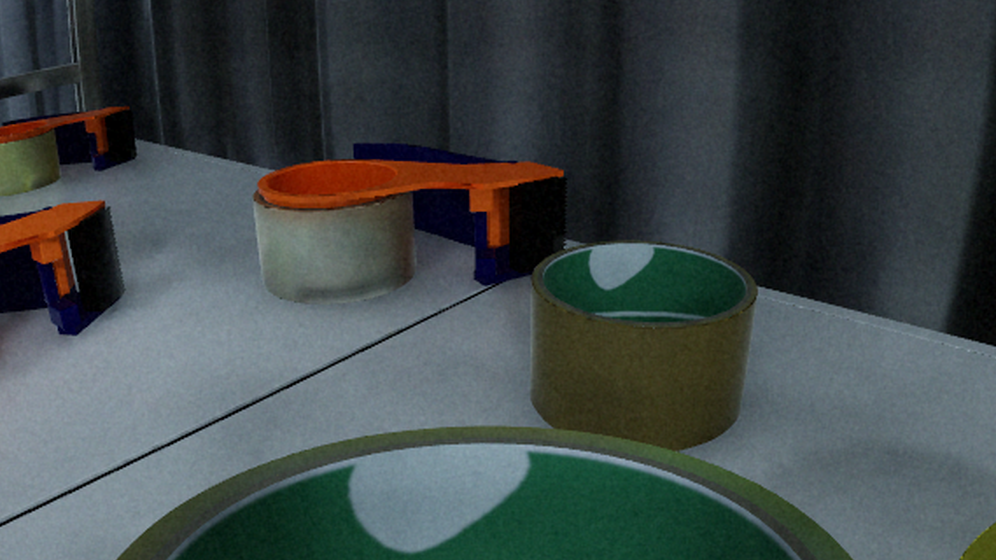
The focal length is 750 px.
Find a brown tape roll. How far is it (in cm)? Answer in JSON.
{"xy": [659, 352], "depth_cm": 24.2}
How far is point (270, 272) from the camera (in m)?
0.38
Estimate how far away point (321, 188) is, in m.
0.43
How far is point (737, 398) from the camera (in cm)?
26.8
